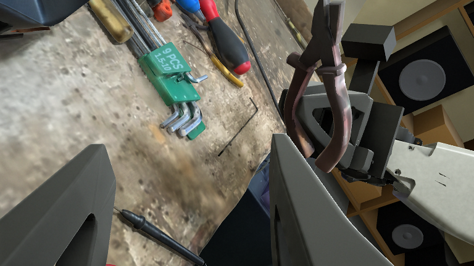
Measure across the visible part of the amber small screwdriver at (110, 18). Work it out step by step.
Actual span ≈ 2.0 cm
Opposite edges: (103, 24), (119, 11)
Span in the image = √((119 − 103)² + (24 − 11)²) = 21 px
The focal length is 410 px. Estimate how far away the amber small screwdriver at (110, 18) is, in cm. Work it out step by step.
Depth = focal length × actual span ÷ span in the image = 410 × 2.0 ÷ 21 = 39.0 cm
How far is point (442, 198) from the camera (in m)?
0.424
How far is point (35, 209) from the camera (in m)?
0.064
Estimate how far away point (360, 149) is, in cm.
34.6
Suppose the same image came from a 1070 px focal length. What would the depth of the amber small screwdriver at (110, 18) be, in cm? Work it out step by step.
Depth = focal length × actual span ÷ span in the image = 1070 × 2.0 ÷ 21 = 101.9 cm
